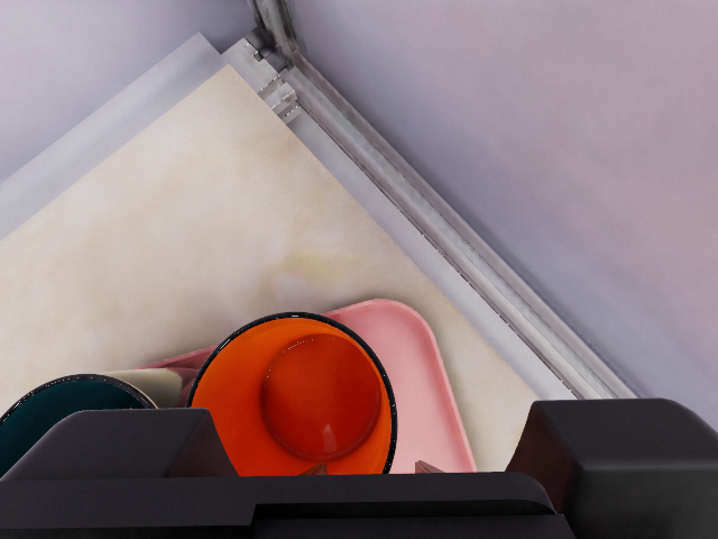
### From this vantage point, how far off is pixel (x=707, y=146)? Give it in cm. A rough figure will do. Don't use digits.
Twelve centimetres.

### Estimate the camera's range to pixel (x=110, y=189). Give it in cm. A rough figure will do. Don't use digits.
Twenty-eight centimetres.

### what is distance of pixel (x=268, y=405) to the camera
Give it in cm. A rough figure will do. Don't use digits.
Twenty-three centimetres.

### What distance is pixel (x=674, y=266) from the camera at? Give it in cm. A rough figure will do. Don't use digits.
Sixteen centimetres.

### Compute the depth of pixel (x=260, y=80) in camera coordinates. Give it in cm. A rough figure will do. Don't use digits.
Thirty-one centimetres.

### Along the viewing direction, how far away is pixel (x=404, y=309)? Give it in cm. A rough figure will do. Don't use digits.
Twenty-three centimetres.

